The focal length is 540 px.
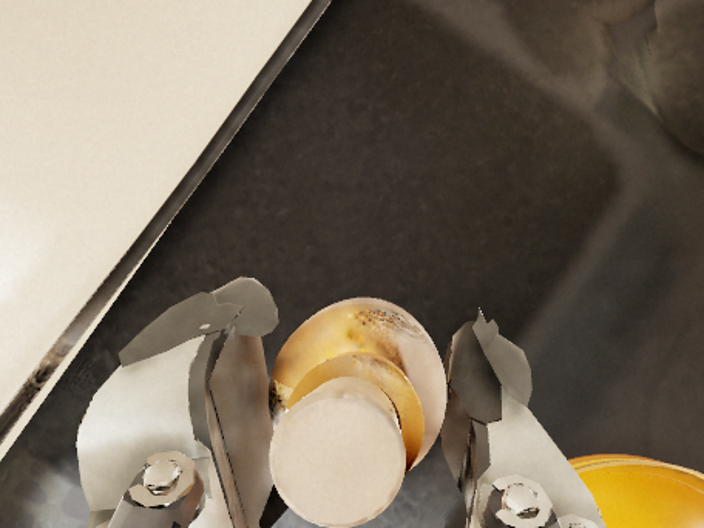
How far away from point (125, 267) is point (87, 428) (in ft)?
0.343

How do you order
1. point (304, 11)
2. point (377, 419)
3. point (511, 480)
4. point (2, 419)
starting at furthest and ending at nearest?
point (304, 11) → point (2, 419) → point (511, 480) → point (377, 419)

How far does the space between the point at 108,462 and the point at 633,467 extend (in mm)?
157

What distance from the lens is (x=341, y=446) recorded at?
60mm

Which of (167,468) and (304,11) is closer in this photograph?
(167,468)

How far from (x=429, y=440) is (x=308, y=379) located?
0.099 ft

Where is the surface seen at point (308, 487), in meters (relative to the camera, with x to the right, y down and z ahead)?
(-0.005, 0.025, 0.060)

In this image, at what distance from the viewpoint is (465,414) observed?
103 mm

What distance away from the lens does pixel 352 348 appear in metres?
0.093

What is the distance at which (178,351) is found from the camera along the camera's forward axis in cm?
8.9

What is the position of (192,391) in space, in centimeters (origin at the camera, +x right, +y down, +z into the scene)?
(-2.5, 2.0, 8.4)

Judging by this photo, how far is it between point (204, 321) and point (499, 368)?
5.6 centimetres

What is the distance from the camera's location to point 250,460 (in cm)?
10.7

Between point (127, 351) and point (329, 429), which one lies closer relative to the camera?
point (329, 429)

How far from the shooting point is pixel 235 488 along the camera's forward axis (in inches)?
4.08

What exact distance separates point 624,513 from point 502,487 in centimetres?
11.9

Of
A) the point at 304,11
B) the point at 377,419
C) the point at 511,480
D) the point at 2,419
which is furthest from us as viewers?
the point at 304,11

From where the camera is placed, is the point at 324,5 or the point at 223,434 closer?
the point at 223,434

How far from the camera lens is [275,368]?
0.330 feet

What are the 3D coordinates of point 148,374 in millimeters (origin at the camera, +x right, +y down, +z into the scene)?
(-32, 17, 85)

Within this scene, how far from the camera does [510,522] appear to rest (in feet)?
0.247

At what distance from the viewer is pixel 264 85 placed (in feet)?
0.611
